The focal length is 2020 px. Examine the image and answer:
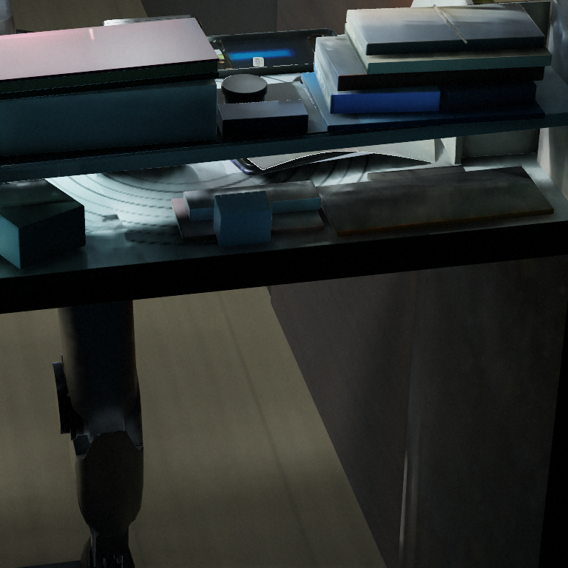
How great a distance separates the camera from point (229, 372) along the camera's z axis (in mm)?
2717

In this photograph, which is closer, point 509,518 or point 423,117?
point 423,117

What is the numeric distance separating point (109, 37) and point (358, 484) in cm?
110.9

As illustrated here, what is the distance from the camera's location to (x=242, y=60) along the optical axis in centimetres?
179.3

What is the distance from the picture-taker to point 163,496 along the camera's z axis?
2.48m

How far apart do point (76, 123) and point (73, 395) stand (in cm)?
60.1

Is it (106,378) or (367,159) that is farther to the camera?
(106,378)

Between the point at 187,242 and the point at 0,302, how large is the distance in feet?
0.48

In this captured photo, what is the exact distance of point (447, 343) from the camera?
194.6cm

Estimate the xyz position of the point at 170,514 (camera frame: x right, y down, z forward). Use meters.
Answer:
(-0.137, 0.279, 2.451)

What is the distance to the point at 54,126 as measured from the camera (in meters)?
1.43

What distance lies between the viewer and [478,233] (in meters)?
1.55

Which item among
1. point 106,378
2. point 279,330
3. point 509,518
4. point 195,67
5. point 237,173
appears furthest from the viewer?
point 279,330

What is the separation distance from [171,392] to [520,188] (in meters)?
1.15

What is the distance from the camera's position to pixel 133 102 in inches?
56.43

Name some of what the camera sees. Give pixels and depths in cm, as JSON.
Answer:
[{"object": "flat dark grey slab", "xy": [475, 194], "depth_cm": 158.4}]

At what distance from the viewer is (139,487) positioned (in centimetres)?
209.5

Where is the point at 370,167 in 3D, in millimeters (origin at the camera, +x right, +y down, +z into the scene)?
(69, -94, 1633)
